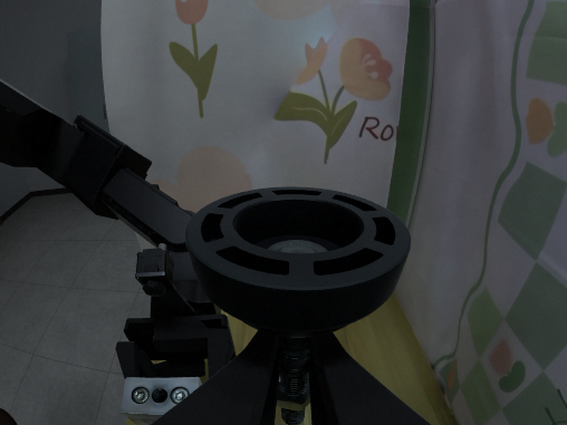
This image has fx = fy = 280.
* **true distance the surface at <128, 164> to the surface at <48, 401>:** 150.5 centimeters
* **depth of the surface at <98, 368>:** 109.3 centimeters
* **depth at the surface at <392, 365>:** 47.2 centimeters
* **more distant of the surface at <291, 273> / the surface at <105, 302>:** the surface at <105, 302>
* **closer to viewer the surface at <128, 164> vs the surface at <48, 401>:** the surface at <128, 164>
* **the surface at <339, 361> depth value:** 6.3 centimeters
